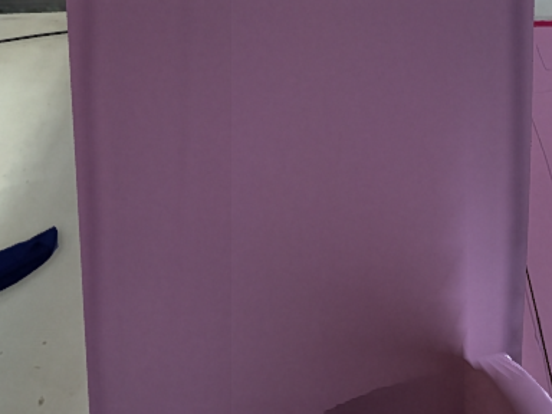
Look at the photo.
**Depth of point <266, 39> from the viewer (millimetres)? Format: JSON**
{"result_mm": 71}

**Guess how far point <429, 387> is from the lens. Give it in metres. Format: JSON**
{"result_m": 0.064}

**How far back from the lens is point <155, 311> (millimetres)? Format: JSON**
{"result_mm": 71}

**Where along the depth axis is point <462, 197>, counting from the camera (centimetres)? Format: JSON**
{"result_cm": 6.8}

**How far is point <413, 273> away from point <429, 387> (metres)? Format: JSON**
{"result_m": 0.015}

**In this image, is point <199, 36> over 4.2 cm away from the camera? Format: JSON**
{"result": true}

